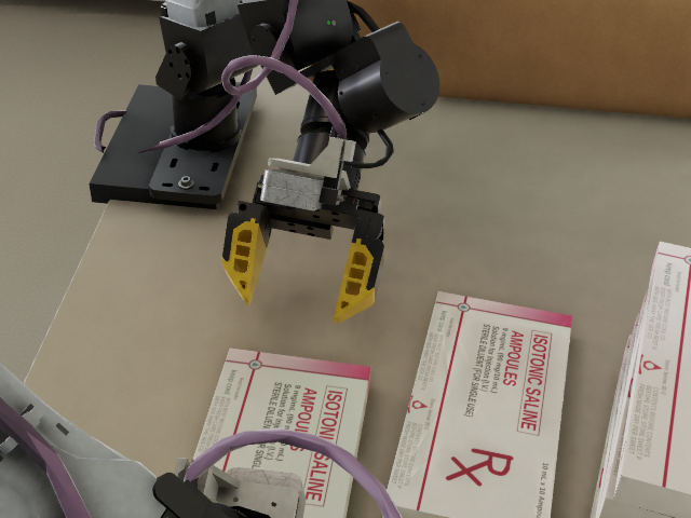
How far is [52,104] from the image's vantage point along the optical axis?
2.47 meters

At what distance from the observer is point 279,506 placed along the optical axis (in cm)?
52.9

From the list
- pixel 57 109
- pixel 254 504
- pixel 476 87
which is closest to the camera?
pixel 254 504

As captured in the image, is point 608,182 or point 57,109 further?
point 57,109

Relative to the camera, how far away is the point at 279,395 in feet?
2.59

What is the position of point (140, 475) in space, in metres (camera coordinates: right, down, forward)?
(-0.072, 0.077, 0.372)

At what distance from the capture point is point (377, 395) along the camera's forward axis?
2.701ft

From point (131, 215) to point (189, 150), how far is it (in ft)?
0.30

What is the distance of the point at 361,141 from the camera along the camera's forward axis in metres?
0.86

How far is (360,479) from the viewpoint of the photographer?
0.43m

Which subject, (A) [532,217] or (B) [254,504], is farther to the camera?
(A) [532,217]

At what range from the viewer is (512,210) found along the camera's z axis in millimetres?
1008

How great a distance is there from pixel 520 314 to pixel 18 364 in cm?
121.7

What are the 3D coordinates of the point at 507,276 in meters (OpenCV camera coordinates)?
(0.145, 0.016, 0.936)

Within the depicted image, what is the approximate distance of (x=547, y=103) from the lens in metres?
1.15

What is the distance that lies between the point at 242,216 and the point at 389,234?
0.651 ft

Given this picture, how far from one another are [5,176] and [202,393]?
1584 millimetres

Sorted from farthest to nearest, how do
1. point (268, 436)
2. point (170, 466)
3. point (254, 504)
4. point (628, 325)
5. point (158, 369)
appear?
point (628, 325) > point (158, 369) > point (170, 466) > point (254, 504) > point (268, 436)

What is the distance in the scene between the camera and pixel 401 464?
2.437 ft

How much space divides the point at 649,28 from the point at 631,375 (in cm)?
50.2

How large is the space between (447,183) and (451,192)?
1.4 centimetres

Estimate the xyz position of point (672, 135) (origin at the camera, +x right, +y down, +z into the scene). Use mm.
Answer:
(347, -132, 1117)
